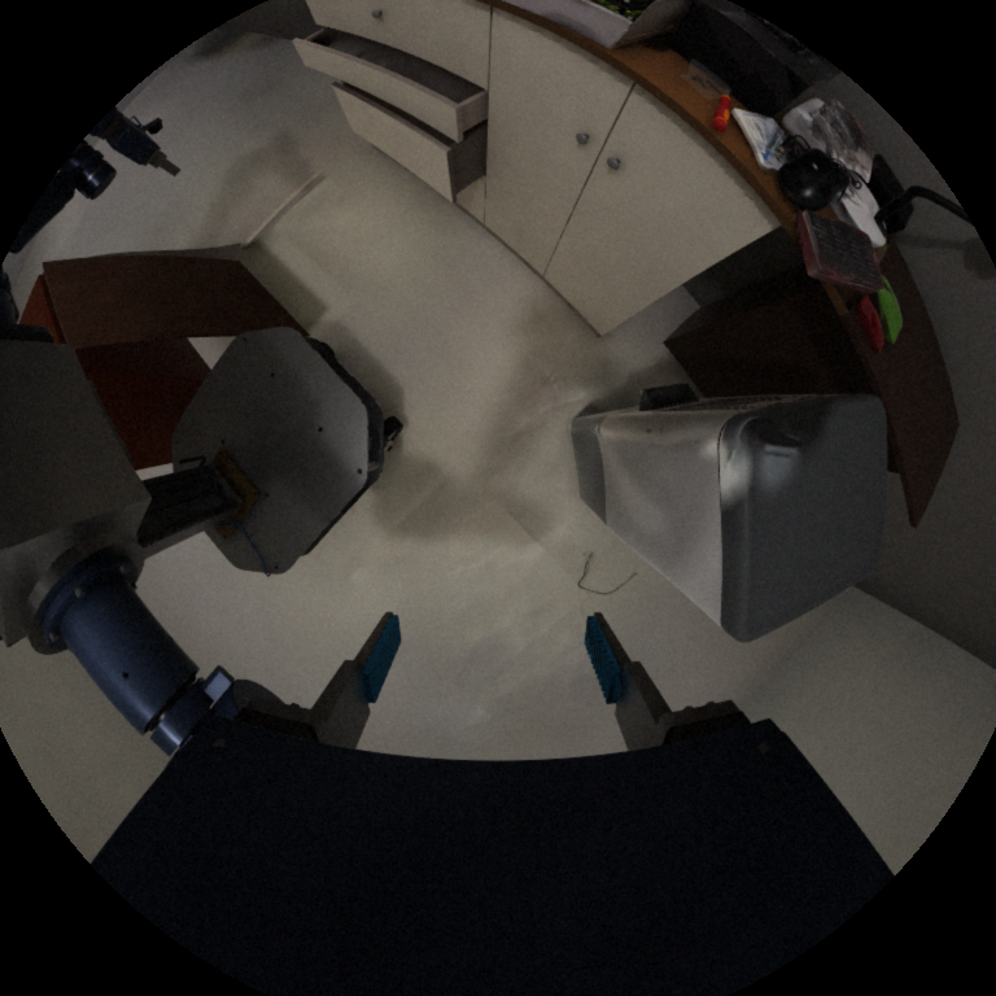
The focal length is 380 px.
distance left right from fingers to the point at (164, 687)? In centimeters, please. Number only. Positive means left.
+28.5

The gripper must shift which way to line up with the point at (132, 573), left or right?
left

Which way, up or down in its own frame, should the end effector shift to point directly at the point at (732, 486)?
up

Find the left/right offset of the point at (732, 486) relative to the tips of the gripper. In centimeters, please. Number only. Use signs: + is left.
-26.6

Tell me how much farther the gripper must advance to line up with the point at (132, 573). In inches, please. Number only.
3.2

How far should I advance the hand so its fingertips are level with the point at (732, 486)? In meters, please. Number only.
0.206

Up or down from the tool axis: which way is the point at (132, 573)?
down

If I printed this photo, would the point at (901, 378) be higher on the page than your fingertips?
yes

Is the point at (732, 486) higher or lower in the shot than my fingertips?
higher

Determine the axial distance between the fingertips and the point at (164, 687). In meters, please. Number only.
0.011

